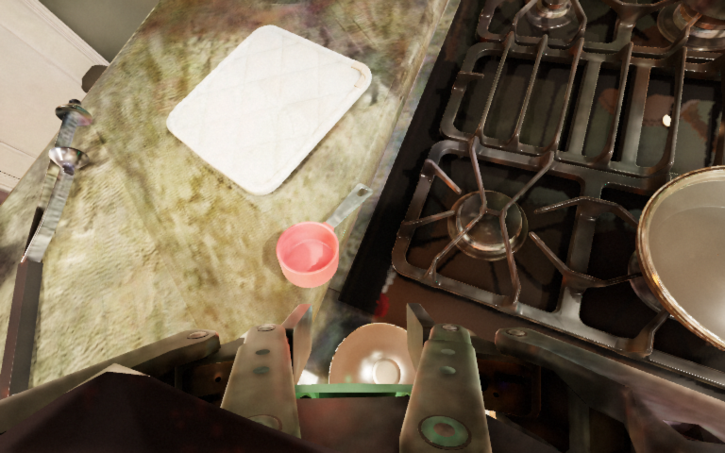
tip-to-measuring cup at (x=315, y=248) offset:
4 centimeters left, 3 centimeters up and 15 centimeters forward
Hand cam up/down from the tool axis for the white quilted pot holder at (x=274, y=132):
up
end-effector offset to the spot at (x=353, y=193):
1 centimeter left, 8 centimeters up and 16 centimeters forward
depth at the white quilted pot holder at (x=274, y=132):
35 centimeters
TCP proximity winner the grate at (x=571, y=303) vs the spot at (x=169, y=238):
the spot at (x=169, y=238)
the spot at (x=97, y=250) ahead of fingertips along the tool axis:
21 centimeters
left or right from the gripper to the white quilted pot holder at (x=274, y=132):
left
the spot at (x=97, y=250) left/right of gripper:
left
